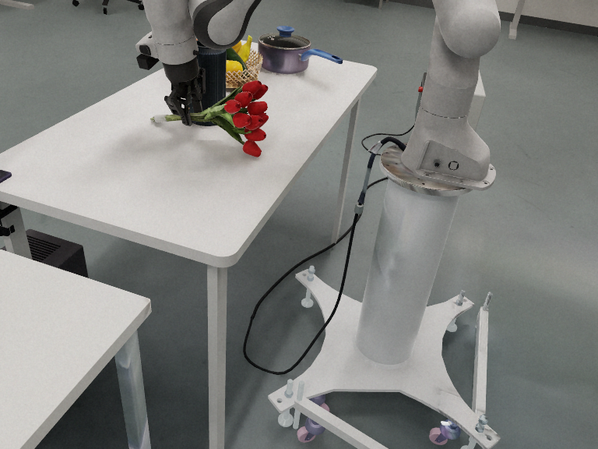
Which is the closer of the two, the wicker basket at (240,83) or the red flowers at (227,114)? The red flowers.
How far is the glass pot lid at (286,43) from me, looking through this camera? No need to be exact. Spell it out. One hundred sixty-eight centimetres.
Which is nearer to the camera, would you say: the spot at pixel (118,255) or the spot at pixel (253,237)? The spot at pixel (253,237).
